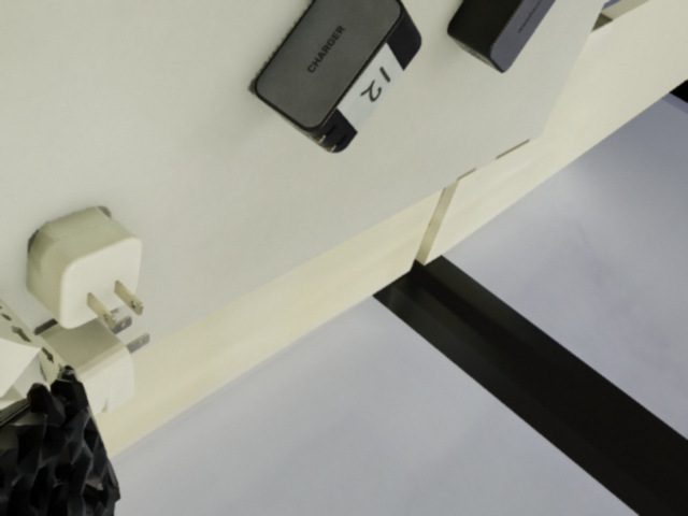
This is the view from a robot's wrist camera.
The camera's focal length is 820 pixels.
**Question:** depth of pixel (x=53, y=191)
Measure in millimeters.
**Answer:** 301 mm

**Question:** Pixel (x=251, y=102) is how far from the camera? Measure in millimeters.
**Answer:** 359 mm

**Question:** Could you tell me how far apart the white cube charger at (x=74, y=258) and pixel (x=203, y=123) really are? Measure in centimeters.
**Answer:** 8.2 cm

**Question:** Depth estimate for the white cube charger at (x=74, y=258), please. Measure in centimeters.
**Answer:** 29.8 cm

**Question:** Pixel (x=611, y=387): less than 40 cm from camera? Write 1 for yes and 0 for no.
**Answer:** 0

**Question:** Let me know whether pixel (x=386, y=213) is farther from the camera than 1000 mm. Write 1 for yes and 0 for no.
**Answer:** 0

